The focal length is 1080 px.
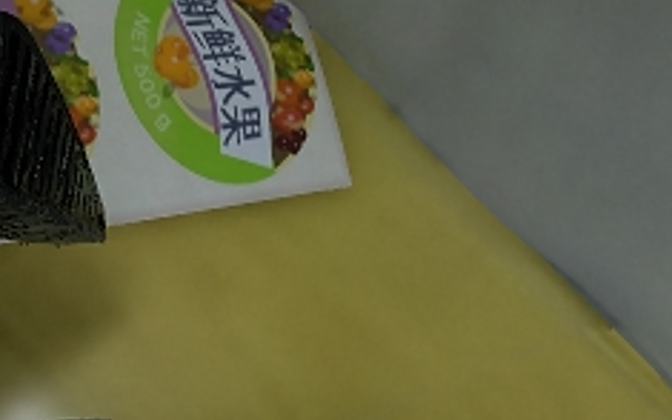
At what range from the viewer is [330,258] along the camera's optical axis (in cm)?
28.0

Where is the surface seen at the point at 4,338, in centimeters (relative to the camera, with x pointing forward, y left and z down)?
(25.4, 7.4, 2.9)

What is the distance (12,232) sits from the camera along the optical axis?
18.3cm

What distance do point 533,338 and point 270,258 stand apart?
7.4 centimetres

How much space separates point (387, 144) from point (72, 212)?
0.430ft

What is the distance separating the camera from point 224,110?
11.05 inches

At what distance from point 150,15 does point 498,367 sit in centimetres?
12.8

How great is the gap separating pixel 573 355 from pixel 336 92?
97 millimetres

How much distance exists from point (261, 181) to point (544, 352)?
0.290 feet

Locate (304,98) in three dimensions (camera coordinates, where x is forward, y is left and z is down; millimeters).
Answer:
(287, 8, -29)

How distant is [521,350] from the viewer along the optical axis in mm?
286

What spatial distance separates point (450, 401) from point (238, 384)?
55 mm

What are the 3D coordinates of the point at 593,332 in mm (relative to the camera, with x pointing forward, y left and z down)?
(293, -71, 34)

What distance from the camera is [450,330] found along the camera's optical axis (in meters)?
0.283

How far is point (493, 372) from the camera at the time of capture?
28.2 centimetres

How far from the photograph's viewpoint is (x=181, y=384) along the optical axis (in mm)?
261

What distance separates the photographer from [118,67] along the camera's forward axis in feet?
0.912

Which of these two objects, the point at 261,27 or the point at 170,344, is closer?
the point at 170,344

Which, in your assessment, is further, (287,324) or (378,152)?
(378,152)

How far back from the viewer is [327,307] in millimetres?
276
